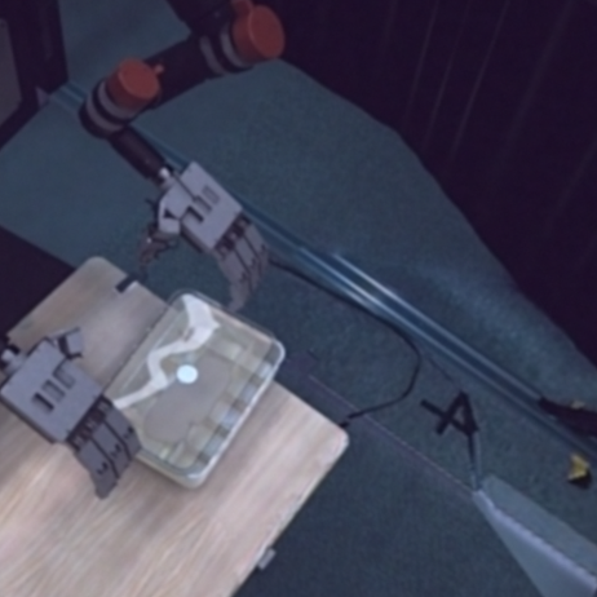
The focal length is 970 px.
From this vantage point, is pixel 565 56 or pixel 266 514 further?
pixel 565 56

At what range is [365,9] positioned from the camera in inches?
106.00

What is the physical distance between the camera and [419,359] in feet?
7.992

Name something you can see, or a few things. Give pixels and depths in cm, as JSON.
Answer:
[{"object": "clear box lid", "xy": [193, 402], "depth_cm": 161.7}]

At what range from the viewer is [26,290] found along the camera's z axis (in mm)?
2130

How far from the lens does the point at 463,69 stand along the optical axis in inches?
99.02

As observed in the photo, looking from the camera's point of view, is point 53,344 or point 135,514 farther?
point 135,514

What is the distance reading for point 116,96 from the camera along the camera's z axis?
1.458m

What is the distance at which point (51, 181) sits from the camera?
2.735 m

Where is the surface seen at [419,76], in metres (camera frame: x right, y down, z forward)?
(0.336, -0.615, 2.689)

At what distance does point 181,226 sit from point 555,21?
1108 mm

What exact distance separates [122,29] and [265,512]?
1916 millimetres

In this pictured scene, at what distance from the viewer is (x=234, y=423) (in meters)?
1.719

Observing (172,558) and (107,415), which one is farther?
(172,558)

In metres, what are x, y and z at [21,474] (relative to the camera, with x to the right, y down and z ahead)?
(-0.459, 0.293, 1.638)

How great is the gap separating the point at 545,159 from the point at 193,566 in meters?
1.360

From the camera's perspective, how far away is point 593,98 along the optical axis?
2182 mm

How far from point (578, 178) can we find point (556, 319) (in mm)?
500
